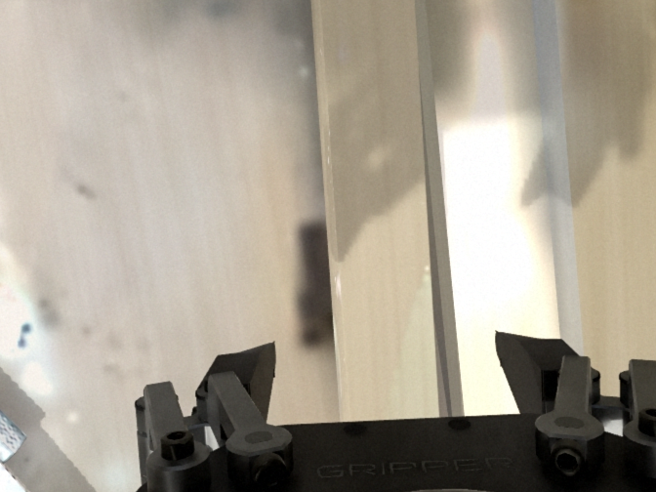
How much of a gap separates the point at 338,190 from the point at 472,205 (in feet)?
0.23

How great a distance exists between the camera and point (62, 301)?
10.76 inches

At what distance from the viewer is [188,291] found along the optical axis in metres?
0.28

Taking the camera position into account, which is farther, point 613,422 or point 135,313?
point 135,313

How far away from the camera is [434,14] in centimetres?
27.6

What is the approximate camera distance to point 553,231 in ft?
0.96

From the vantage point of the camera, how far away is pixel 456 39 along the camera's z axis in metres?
0.28

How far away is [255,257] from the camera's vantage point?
28.0 centimetres

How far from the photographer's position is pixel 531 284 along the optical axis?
29.7 cm

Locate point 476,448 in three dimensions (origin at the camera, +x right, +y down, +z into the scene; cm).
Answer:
(2.6, 3.5, 12.3)

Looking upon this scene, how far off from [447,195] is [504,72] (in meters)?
0.06

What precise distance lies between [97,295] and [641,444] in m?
0.22

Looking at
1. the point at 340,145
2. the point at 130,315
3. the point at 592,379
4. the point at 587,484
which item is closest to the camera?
the point at 587,484

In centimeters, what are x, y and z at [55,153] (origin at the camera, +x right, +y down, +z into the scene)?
(-10.5, -3.6, 26.5)

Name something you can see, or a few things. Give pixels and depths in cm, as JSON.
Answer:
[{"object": "long narrow pale wooden strip", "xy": [359, 169], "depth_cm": 25.0}]

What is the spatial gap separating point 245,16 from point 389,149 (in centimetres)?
8.1

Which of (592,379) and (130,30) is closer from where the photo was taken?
(592,379)

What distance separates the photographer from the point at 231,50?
10.55 inches
